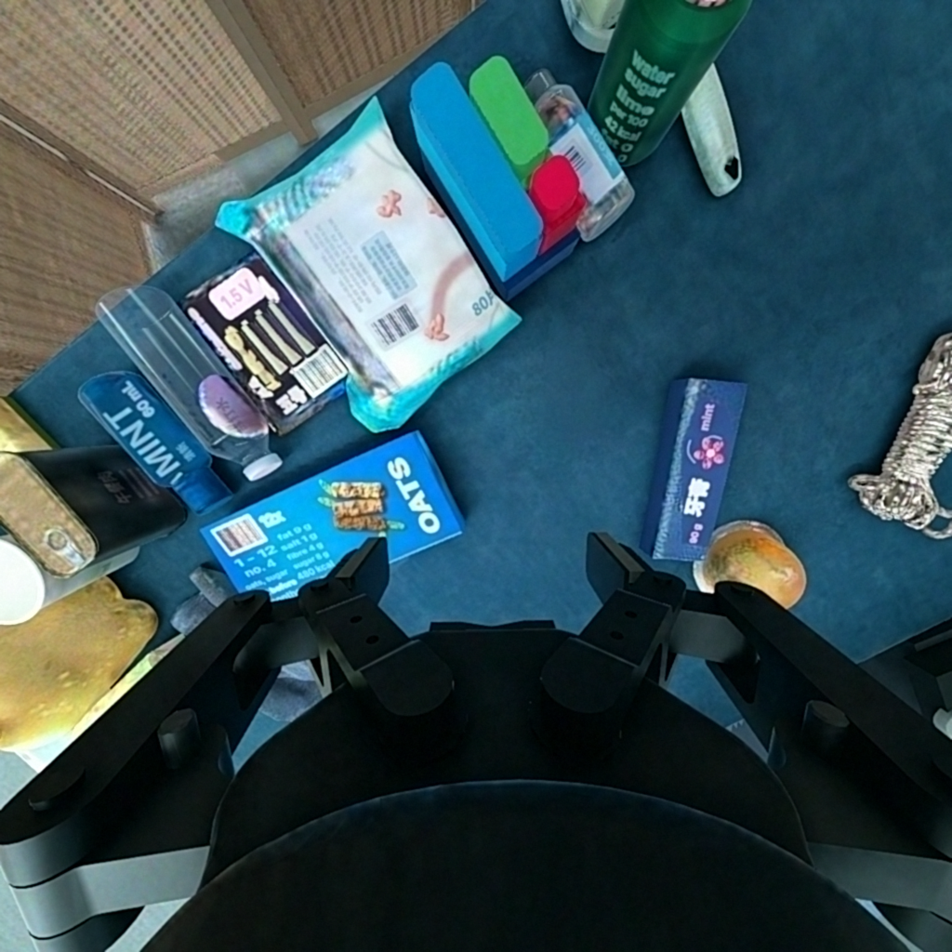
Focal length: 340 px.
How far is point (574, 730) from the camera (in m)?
0.05
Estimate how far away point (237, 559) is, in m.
0.31
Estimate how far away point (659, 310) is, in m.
0.30
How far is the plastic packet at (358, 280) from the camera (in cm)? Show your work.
Physical span ≈ 13.3 cm
Opposite edges: (309, 316), (448, 218)
Span in pixels = √((448 - 309)² + (316 - 218)²) = 170 px
Depth = focal length × physical span / span in pixels = 340 × 13.3 / 170 = 26.6 cm
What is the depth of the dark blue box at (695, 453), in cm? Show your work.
Physical span ≈ 16.0 cm
Opposite edges: (674, 559), (710, 380)
Span in pixels = √((710 - 674)² + (559 - 380)²) = 183 px
Depth = focal length × physical span / span in pixels = 340 × 16.0 / 183 = 29.7 cm
